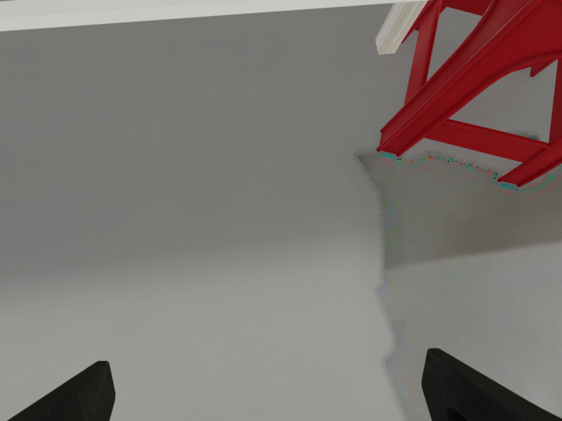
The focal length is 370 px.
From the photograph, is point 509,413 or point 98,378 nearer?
point 509,413

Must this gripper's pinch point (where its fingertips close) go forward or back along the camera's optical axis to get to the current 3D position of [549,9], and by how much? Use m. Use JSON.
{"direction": "forward", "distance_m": 0.312}

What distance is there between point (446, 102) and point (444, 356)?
0.601 m

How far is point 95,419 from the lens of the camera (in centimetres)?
9.5

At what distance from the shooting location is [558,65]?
0.763 meters

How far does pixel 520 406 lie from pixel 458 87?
59.0 centimetres

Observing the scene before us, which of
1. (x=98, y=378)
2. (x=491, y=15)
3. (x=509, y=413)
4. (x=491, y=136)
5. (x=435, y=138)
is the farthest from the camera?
(x=435, y=138)

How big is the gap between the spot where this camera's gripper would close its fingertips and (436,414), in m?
0.046

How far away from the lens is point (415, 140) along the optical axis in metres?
0.732

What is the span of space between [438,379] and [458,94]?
58.6 cm

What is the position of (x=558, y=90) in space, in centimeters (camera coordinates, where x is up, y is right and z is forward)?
(24.2, 55.7, 74.5)

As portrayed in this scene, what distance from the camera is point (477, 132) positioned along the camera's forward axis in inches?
26.17

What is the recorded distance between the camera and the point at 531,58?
48.4 cm

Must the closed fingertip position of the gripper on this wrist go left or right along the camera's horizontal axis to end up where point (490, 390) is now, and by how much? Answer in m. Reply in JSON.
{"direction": "right", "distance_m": 0.048}

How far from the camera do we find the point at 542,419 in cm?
6.8

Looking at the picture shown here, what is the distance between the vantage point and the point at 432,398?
0.101 meters

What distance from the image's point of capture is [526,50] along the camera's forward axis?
0.476 meters

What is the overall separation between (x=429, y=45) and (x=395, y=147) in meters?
0.202

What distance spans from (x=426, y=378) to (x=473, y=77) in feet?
1.820

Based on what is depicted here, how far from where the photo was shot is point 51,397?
82 millimetres

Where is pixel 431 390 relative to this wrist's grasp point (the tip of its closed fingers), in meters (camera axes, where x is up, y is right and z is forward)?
(-0.003, 0.045, -0.004)

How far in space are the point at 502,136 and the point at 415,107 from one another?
158mm

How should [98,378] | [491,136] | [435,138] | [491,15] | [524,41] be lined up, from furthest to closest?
[435,138], [491,136], [491,15], [524,41], [98,378]

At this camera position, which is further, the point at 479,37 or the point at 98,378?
the point at 479,37

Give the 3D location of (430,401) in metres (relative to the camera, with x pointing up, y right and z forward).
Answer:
(-0.053, 0.041, 0.102)

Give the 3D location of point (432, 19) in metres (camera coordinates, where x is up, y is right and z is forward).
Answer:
(0.363, 0.287, 0.702)
